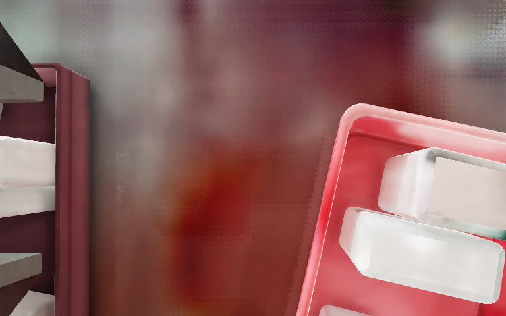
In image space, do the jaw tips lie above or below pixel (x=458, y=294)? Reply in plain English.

In the image, the jaw tips are above pixel (x=458, y=294).

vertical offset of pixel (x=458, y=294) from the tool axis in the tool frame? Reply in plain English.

The up/down offset of pixel (x=458, y=294) from the tool axis, in gripper coordinates, is 40 mm down.

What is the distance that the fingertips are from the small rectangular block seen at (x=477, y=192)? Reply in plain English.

The gap from the gripper tips to the small rectangular block seen at (x=477, y=192) is around 156 mm.

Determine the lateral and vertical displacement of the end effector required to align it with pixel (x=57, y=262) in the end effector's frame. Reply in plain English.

In the gripper frame, pointing the fingers straight at pixel (x=57, y=262) calls for a shift of 15 mm to the left and 38 mm down.

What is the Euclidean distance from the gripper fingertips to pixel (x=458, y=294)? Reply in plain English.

From the end effector fingertips to pixel (x=458, y=294) it is 155 mm.

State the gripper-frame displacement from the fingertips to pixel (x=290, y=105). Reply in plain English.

Getting the fingertips onto pixel (x=290, y=105) requires moving 91 mm to the right, 38 mm up and 103 mm forward.

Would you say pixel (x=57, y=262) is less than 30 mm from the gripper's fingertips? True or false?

False.

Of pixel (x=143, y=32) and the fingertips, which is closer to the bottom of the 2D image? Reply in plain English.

The fingertips are nearer the bottom of the 2D image than pixel (x=143, y=32).

